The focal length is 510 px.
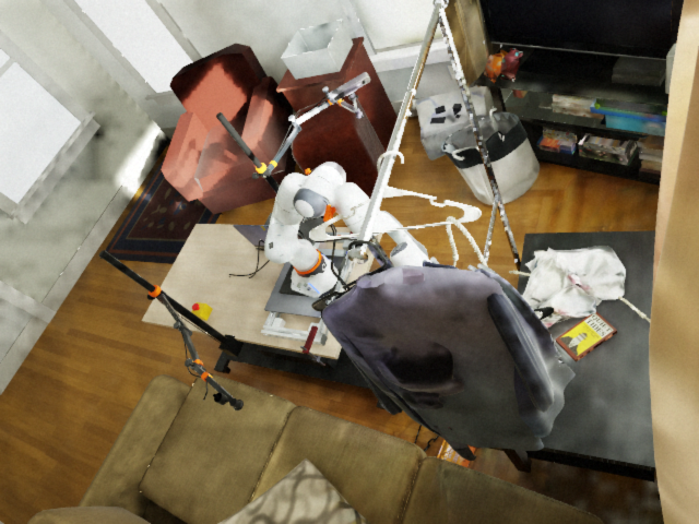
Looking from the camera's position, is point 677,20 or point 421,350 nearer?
point 421,350

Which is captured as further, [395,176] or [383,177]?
[395,176]

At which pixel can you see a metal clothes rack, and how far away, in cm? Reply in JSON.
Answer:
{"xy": [417, 73], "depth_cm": 117.6}

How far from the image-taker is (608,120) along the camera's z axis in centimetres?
253.9

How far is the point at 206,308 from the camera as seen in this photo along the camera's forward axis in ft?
7.823

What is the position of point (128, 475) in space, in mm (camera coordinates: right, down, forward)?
(-1026, 990, 2351)

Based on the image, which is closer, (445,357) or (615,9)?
(445,357)

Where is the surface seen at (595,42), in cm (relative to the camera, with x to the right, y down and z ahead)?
(113.8, -101.6, 234.1)

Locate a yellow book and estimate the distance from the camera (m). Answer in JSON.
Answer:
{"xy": [593, 324], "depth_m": 1.861}

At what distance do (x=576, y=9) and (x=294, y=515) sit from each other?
95.57 inches

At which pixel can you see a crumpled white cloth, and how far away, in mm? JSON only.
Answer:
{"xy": [580, 271], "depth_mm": 1953}

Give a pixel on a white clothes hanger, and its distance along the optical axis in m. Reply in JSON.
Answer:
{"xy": [474, 211], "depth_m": 1.202}

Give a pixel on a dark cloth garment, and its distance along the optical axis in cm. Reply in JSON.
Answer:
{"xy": [508, 366], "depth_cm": 121.4}

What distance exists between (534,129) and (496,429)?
215.0cm

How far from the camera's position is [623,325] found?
183.4 centimetres

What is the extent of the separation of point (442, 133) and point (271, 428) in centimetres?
206.3

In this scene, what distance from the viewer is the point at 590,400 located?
5.727 feet

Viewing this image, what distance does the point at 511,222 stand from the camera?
2.843m

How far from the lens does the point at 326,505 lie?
1.836 metres

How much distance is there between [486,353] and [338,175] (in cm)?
76.1

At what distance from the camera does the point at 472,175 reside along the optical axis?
282.7cm

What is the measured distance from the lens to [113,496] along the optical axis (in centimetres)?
230.4
